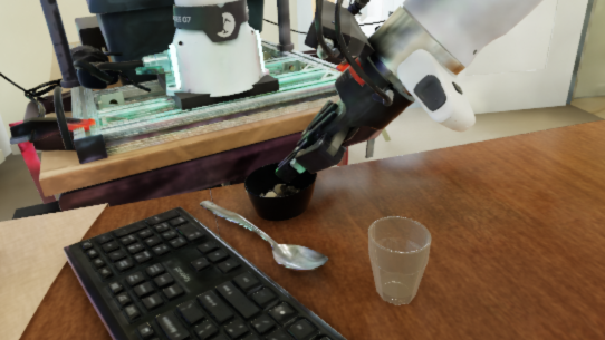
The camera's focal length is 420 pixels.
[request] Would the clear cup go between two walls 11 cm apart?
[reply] yes
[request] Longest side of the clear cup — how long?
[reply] 7.4 cm
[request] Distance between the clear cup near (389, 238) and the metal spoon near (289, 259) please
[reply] 10.5 cm
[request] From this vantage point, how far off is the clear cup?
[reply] 37.8 cm
